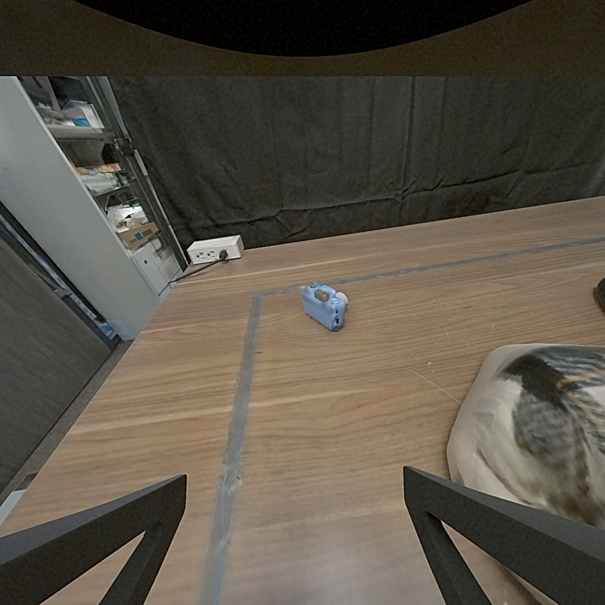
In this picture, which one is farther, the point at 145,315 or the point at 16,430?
the point at 145,315

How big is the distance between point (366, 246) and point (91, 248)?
161.9cm

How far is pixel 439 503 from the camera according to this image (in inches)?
2.63

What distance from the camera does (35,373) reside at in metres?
1.189

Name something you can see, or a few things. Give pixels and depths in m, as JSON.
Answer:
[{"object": "white power outlet box", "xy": [214, 254], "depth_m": 0.609}]

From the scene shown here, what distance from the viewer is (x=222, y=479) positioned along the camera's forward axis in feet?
0.698

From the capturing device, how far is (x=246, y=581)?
162 mm

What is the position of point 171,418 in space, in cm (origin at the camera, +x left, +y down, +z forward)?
(16.1, 14.2, 26.9)

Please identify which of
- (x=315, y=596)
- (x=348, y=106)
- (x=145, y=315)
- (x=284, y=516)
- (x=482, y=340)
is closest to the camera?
(x=315, y=596)

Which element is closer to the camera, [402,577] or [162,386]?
[402,577]

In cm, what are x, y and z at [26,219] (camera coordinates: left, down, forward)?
(149.6, -45.1, 118.8)

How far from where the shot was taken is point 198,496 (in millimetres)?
205

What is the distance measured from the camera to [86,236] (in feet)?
4.159

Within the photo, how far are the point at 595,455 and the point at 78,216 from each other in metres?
1.868

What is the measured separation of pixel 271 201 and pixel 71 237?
53.84 inches

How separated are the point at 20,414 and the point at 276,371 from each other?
166.9cm

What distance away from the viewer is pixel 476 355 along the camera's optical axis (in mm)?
287

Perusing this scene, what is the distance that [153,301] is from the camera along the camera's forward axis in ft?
5.152
